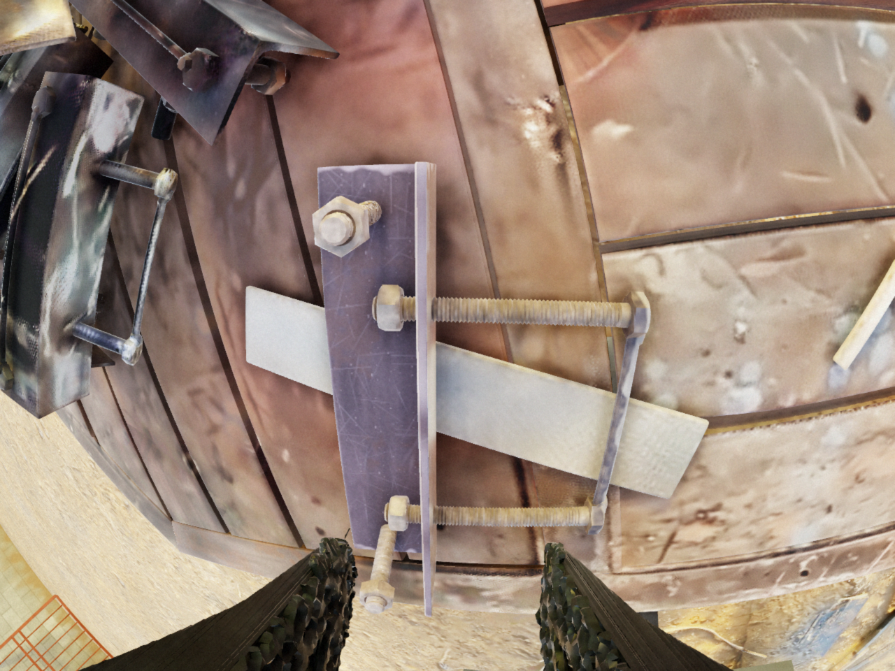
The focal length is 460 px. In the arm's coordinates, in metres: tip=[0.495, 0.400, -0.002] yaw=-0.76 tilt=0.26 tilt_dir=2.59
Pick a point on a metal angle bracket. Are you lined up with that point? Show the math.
Metal angle bracket: at (361, 263)
Where the gripper would land: (510, 402)
Error right in the image ≈ -0.051 m
Error up in the image ≈ 0.048 m
Image right, in the arm's axes = (cos(yaw), sin(yaw)) = (cos(-0.76), sin(-0.76)) = (0.725, -0.689)
Image up, in the arm's axes = (-sin(yaw), cos(yaw)) = (0.689, 0.725)
Move = error right * image right + error up * image up = -0.051 * (0.725, -0.689) + 0.048 * (0.689, 0.725) = (-0.004, 0.070) m
Target = tip + move = (0.495, 0.400) + (-0.004, 0.070) = (0.491, 0.470) m
Length of the move = sqrt((-0.004)^2 + 0.070^2) = 0.070 m
Lined up (within 0.02 m)? 0.070 >= 0.02, so no
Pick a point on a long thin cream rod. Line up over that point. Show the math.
Long thin cream rod: at (871, 321)
Where the gripper would land: (510, 402)
Error right in the image ≈ 0.130 m
Error up in the image ≈ 0.046 m
Image right, in the arm's axes = (cos(yaw), sin(yaw)) = (cos(-0.76), sin(-0.76)) = (0.725, -0.689)
Image up, in the arm's axes = (-sin(yaw), cos(yaw)) = (0.689, 0.725)
Move = error right * image right + error up * image up = 0.130 * (0.725, -0.689) + 0.046 * (0.689, 0.725) = (0.126, -0.056) m
Target = tip + move = (0.495, 0.400) + (0.126, -0.056) = (0.621, 0.344) m
Length of the move = sqrt(0.126^2 + (-0.056)^2) = 0.138 m
Lined up already (within 0.02 m)? 0.138 >= 0.02, so no
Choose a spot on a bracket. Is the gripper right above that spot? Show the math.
Bracket: at (65, 157)
Where the gripper would land: (510, 402)
Error right in the image ≈ -0.183 m
Error up in the image ≈ 0.099 m
Image right, in the arm's axes = (cos(yaw), sin(yaw)) = (cos(-0.76), sin(-0.76)) = (0.725, -0.689)
Image up, in the arm's axes = (-sin(yaw), cos(yaw)) = (0.689, 0.725)
Move = error right * image right + error up * image up = -0.183 * (0.725, -0.689) + 0.099 * (0.689, 0.725) = (-0.064, 0.198) m
Target = tip + move = (0.495, 0.400) + (-0.064, 0.198) = (0.431, 0.598) m
Length of the move = sqrt((-0.064)^2 + 0.198^2) = 0.208 m
Lined up (within 0.02 m)? 0.208 >= 0.02, so no
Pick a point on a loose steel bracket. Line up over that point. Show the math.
Loose steel bracket: at (195, 45)
Where the gripper would land: (510, 402)
Error right in the image ≈ -0.100 m
Error up in the image ≈ 0.127 m
Image right, in the arm's axes = (cos(yaw), sin(yaw)) = (cos(-0.76), sin(-0.76)) = (0.725, -0.689)
Image up, in the arm's axes = (-sin(yaw), cos(yaw)) = (0.689, 0.725)
Move = error right * image right + error up * image up = -0.100 * (0.725, -0.689) + 0.127 * (0.689, 0.725) = (0.015, 0.161) m
Target = tip + move = (0.495, 0.400) + (0.015, 0.161) = (0.510, 0.561) m
Length of the move = sqrt(0.015^2 + 0.161^2) = 0.162 m
Lined up already (within 0.02 m)? 0.162 >= 0.02, so no
